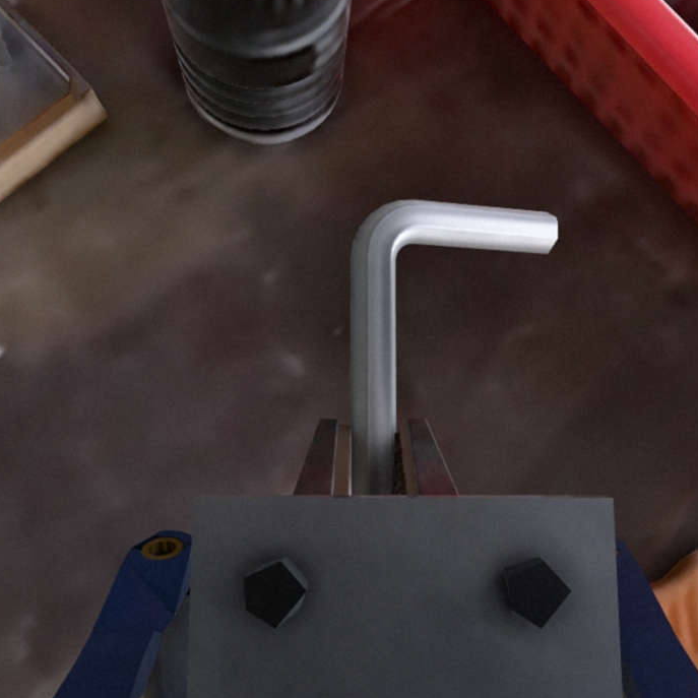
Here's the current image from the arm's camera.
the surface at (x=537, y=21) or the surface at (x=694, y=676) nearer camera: The surface at (x=694, y=676).
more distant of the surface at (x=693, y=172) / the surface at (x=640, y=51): The surface at (x=693, y=172).
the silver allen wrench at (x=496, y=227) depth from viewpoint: 17.6 cm.
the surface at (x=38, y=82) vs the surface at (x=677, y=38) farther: The surface at (x=38, y=82).
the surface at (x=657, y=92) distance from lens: 20.2 cm.
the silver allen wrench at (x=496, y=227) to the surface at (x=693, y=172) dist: 8.2 cm.
